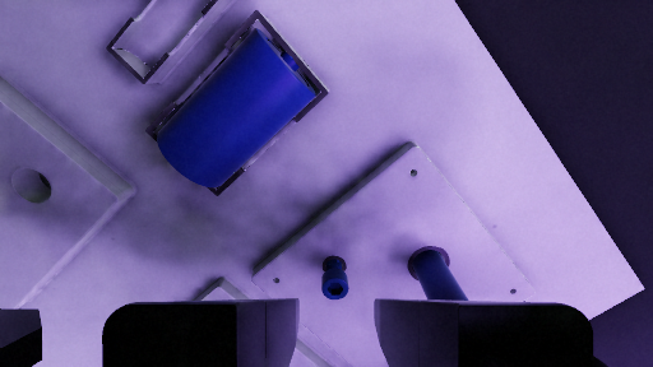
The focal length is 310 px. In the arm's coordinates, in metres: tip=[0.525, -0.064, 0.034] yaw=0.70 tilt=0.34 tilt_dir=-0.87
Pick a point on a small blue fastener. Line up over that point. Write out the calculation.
Small blue fastener: at (334, 282)
Where the gripper would land: (335, 285)
Offset right in the image ≈ 0.000 m
Offset up in the image ≈ 0.006 m
Image right, in the arm's axes = (cos(yaw), sin(yaw)) = (cos(0.70), sin(0.70)) = (0.765, 0.644)
Image up, in the arm's axes = (-sin(yaw), cos(yaw)) = (-0.644, 0.765)
Move = offset right × image right + offset up × image up = 0.000 × (0.765, 0.644) + 0.006 × (-0.644, 0.765) = (-0.004, 0.005) m
Goal = tip + move = (0.525, -0.064) + (-0.004, 0.005) = (0.521, -0.059) m
Length of the move = √((-0.004)² + 0.005²) = 0.006 m
Lined up already (within 0.02 m)? 0.006 < 0.02, so yes
